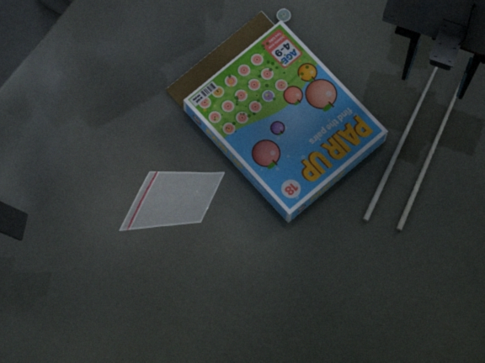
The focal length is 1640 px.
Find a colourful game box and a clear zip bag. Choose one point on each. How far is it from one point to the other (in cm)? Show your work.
Colourful game box: at (288, 122), depth ≈ 188.2 cm
Clear zip bag: at (158, 207), depth ≈ 188.6 cm
Gap across the image ≈ 17.8 cm
Depth gap = 188.6 - 188.2 = 0.4 cm
Total distance = √(gap across the image² + depth gap²) = √(17.8² + 0.4²) = 17.8 cm
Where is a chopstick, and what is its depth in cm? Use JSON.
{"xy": [429, 159], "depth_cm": 189.5}
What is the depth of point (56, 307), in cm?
186.3
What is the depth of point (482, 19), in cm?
173.5
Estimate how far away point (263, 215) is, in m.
1.887
